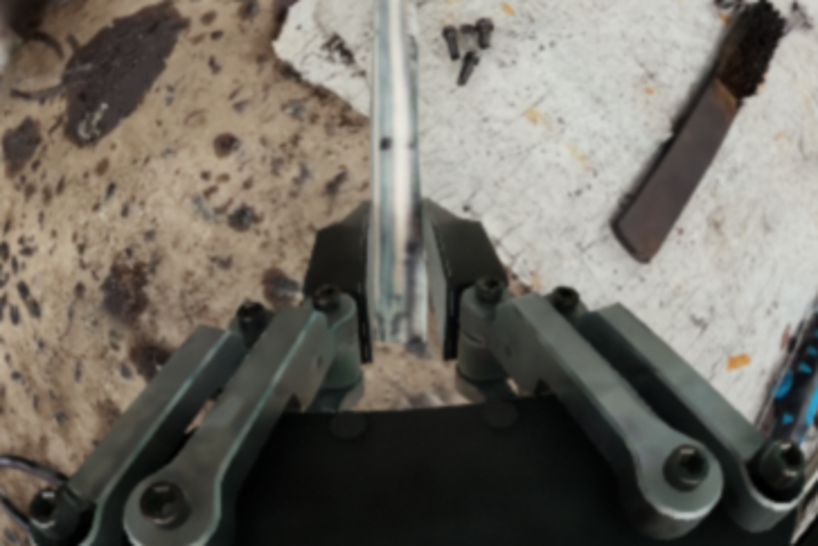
- How much more forward travel do the fingers need to be level with the wire brush at column 708, row 111 in cm? Roughly is fine.
- ~8 centimeters
- Report the wire brush at column 708, row 111's offset above or below the gripper's aim line in the tool frame. Use cm. Roughly is fine.
- Up by 3 centimeters
- Left or right: where is the wire brush at column 708, row 111 relative to the jaws?
- Right
